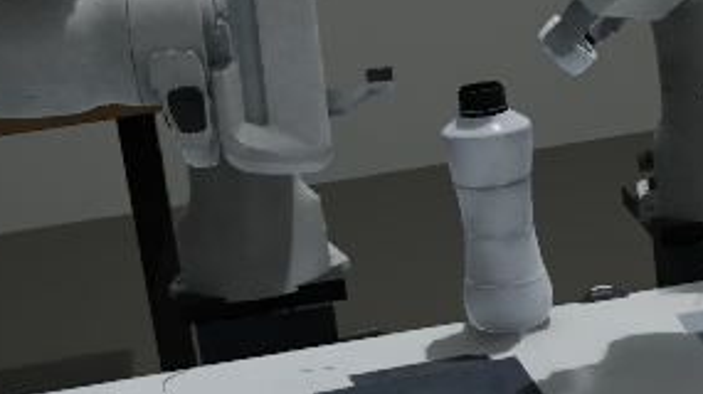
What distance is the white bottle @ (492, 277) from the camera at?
1.42 meters

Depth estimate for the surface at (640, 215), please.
2.06 meters

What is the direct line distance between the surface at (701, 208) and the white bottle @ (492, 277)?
0.64 meters

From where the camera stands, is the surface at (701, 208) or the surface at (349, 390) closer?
the surface at (349, 390)

